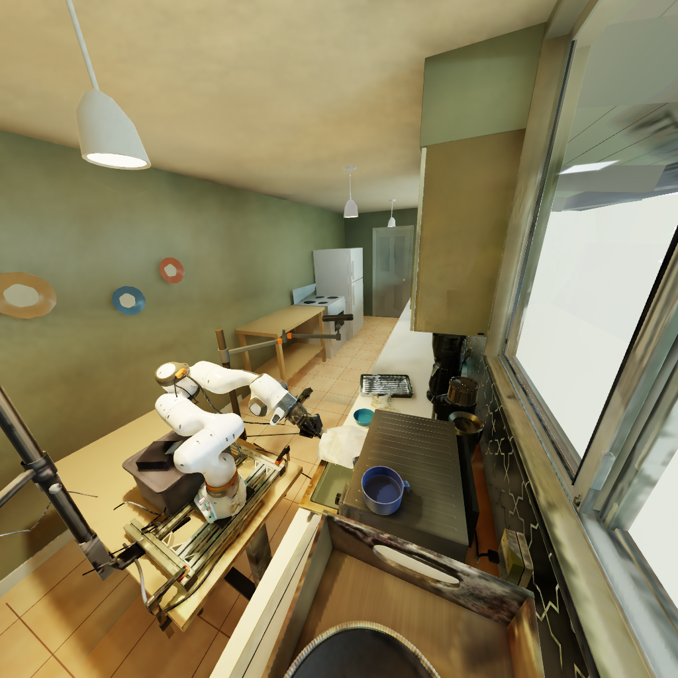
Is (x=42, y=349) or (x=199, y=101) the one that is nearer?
(x=199, y=101)

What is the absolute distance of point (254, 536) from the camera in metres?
0.98

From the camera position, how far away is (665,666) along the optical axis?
333 mm

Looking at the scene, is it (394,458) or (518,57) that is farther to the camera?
(518,57)

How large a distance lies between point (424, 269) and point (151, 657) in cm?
229.5

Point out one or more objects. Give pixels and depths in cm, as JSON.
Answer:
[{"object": "rectangular slatted rack", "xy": [402, 384], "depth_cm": 158.2}, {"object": "white cloth", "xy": [348, 437], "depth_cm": 89.8}, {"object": "black rectangular box", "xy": [156, 457], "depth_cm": 101.0}]

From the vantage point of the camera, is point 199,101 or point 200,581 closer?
point 200,581

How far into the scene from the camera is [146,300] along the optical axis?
200.9 cm

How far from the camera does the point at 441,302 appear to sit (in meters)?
1.21

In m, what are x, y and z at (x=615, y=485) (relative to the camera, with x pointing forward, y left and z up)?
(0.478, -0.541, -0.287)

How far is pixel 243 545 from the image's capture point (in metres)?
0.92

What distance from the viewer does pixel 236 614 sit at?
51.44 inches

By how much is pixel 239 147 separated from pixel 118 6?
106.5cm

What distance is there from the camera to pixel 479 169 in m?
0.98

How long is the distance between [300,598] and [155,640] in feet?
5.30

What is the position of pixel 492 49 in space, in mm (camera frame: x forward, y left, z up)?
(858, -538, 1016)

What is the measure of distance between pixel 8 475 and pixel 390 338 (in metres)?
2.73

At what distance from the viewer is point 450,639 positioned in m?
0.38
